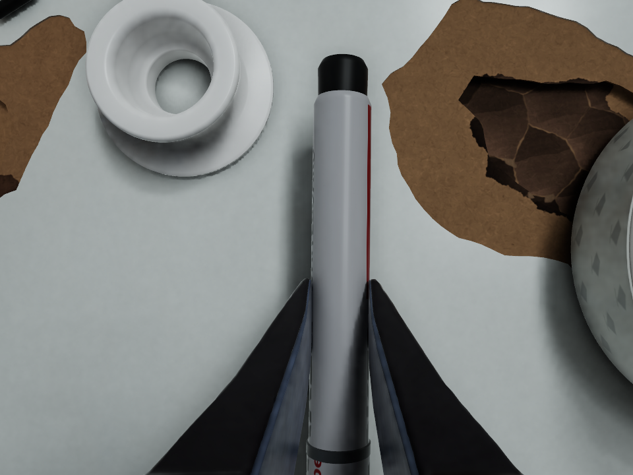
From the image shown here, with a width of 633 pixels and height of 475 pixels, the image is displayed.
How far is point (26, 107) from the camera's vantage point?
0.178 m

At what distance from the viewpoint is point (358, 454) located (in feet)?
0.409

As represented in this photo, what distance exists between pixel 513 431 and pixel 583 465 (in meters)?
0.025

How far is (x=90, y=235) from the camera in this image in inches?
6.85

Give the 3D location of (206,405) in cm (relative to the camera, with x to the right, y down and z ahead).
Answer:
(-3.6, 5.5, 17.0)

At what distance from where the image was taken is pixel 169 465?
84 millimetres

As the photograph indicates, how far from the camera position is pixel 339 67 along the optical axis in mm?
130

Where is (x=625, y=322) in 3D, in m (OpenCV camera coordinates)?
(0.086, 0.024, 0.136)

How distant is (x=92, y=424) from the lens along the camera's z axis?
0.564ft

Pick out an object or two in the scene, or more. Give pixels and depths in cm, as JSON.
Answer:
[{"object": "marker pen", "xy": [333, 416], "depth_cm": 12.4}, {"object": "white round container", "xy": [210, 141], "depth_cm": 16.8}]

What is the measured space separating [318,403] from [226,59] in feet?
0.325

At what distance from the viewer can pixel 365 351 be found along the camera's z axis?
0.128m

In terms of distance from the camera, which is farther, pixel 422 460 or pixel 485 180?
pixel 485 180

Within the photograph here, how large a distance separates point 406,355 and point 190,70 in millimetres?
123

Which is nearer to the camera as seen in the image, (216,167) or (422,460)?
(422,460)

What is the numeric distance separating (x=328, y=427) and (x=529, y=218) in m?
0.096

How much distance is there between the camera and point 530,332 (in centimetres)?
16.4
